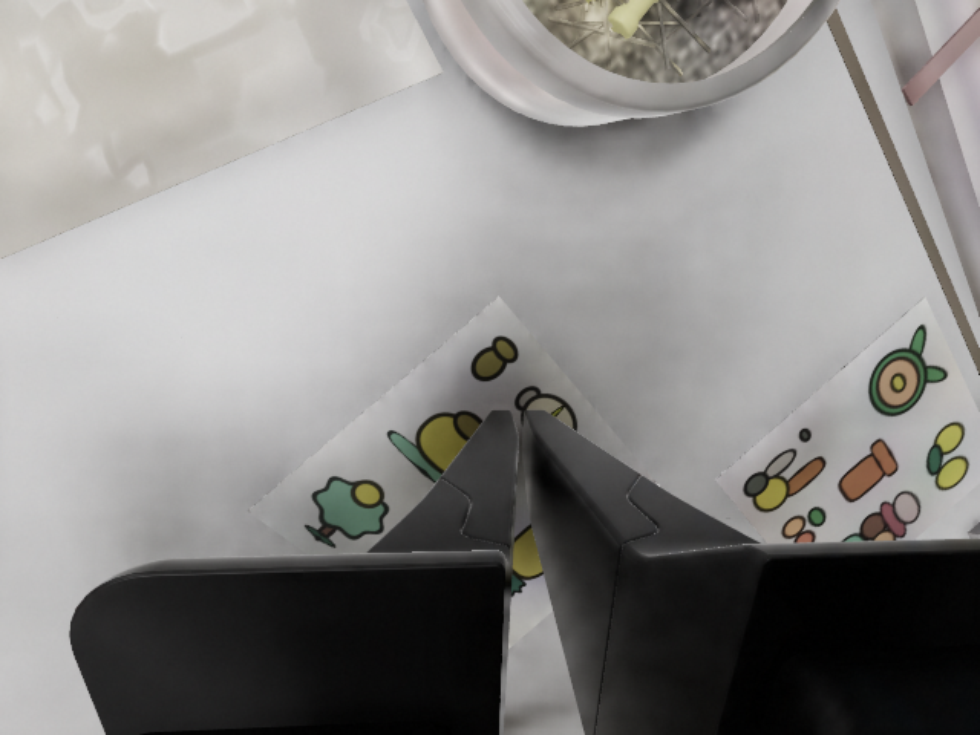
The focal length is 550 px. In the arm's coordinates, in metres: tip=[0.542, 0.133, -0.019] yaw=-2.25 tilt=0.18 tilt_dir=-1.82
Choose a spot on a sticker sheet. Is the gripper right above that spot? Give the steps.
Sticker sheet: pixel (901, 426)
Spot straight below the gripper: (507, 419)
Error right in the picture ≈ 0.109 m
Error up in the picture ≈ -0.012 m
Picture right, in the arm's axes = (cos(yaw), sin(yaw)) = (cos(-2.25), sin(-2.25)) = (-0.628, -0.778)
Picture up, in the arm's axes = (-sin(yaw), cos(yaw)) = (0.778, -0.628)
Move = error right · picture right + error up · picture up = 0.109 · (-0.628, -0.778) + (-0.012) · (0.778, -0.628) = (-0.078, -0.077) m
New position = tip + move = (0.542, 0.133) + (-0.078, -0.077) = (0.464, 0.056) m
Length of the move = √((-0.078)² + (-0.077)²) = 0.110 m
Lined up (within 0.02 m)? 0.110 ≥ 0.02, so no
